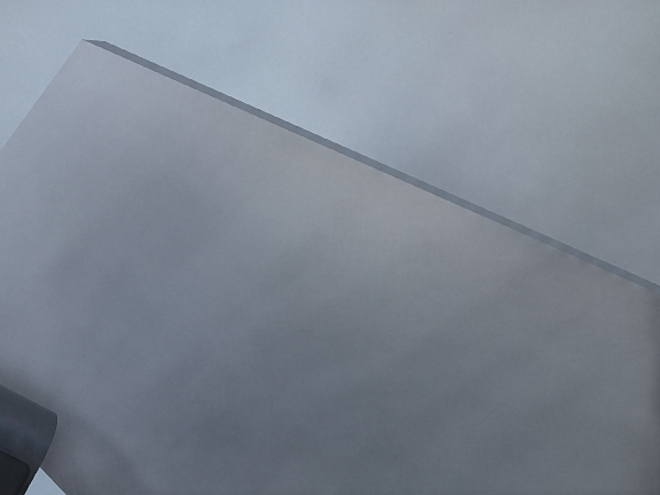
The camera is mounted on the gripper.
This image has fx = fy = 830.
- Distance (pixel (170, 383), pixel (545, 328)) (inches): 1.8
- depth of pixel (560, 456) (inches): 3.8
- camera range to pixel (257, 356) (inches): 3.9
